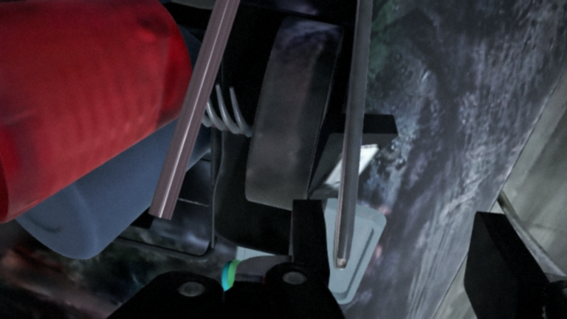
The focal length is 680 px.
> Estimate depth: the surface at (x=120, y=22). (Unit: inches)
9.9
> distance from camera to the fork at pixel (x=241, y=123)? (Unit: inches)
11.3
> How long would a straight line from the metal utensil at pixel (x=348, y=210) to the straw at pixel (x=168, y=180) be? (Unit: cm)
7.6
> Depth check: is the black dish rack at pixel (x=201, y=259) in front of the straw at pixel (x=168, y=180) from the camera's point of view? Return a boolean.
False
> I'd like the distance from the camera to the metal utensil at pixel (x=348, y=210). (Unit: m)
0.217
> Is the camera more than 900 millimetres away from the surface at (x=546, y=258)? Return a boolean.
True
